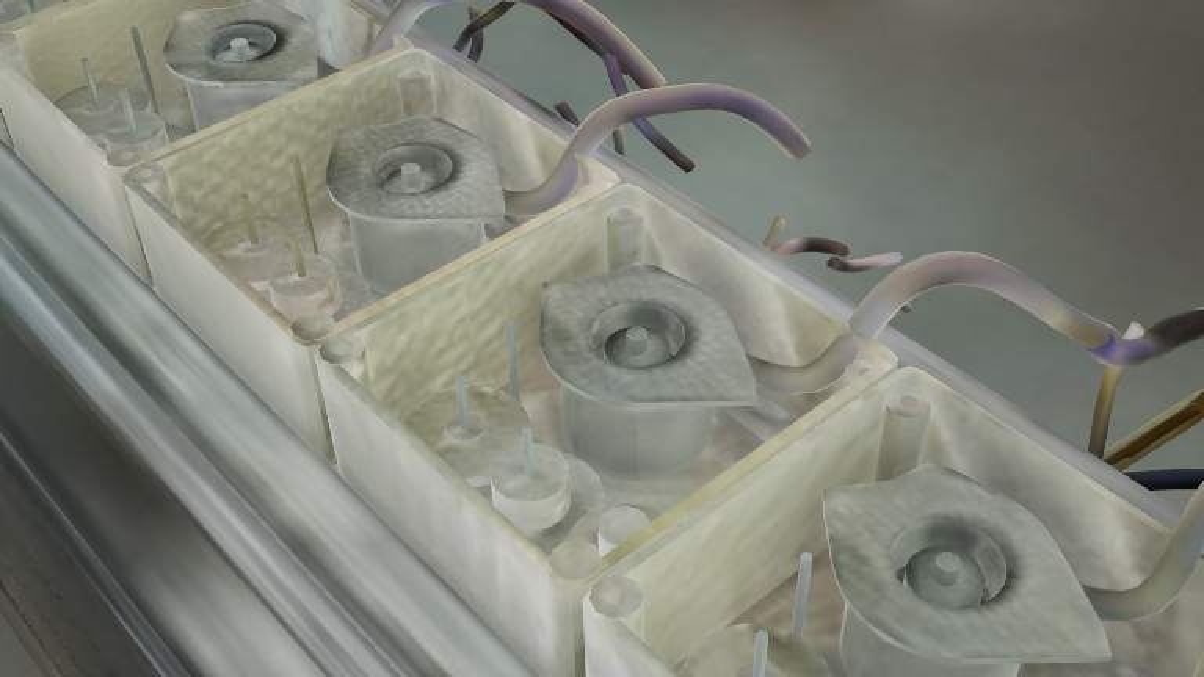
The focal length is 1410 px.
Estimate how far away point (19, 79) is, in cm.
21.9
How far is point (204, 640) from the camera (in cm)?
16.5
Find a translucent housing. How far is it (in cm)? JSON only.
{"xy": [378, 157], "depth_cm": 21.2}
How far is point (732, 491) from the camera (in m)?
0.153
